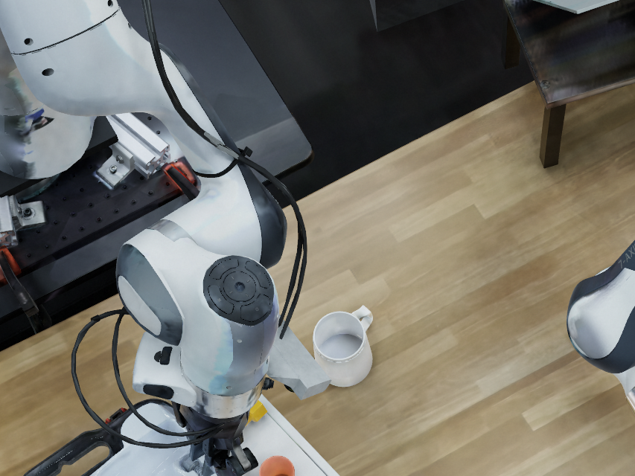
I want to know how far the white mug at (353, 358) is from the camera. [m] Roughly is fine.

2.1

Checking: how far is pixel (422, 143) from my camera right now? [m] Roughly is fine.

2.3

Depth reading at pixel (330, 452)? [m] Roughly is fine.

2.1

